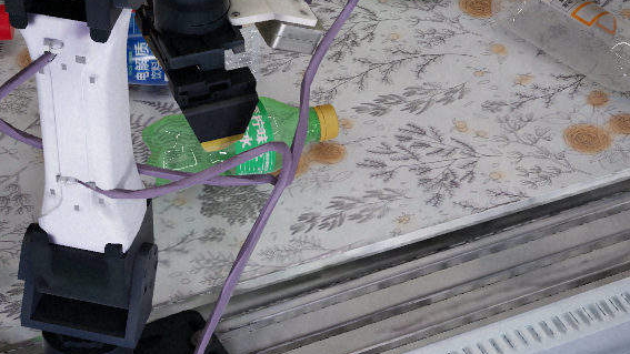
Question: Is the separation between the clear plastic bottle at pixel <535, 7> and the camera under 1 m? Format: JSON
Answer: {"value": false}

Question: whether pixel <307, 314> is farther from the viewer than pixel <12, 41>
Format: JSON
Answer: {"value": false}

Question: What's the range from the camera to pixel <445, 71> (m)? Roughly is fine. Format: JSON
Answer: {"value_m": 1.7}

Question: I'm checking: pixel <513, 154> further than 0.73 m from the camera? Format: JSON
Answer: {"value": true}

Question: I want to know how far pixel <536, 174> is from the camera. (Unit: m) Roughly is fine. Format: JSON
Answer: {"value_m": 1.6}

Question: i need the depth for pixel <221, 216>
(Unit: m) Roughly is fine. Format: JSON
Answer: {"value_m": 1.5}

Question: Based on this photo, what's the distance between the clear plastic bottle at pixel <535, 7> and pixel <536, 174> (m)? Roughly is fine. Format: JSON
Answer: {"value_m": 0.2}

